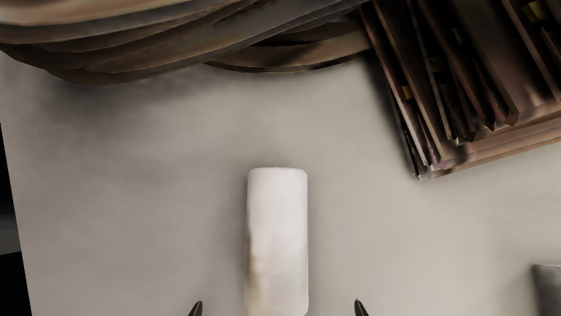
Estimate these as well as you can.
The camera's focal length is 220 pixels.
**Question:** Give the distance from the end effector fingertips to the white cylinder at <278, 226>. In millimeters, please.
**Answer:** 30 millimetres

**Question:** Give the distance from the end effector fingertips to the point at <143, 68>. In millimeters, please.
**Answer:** 134 millimetres

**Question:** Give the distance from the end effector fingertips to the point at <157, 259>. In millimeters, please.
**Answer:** 87 millimetres

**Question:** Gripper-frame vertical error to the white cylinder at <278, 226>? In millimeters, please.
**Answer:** 21 millimetres up

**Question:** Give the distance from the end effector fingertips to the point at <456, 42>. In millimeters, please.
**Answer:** 150 millimetres

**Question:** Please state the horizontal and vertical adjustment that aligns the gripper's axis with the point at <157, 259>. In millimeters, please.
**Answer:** 78 millimetres left, 20 millimetres down

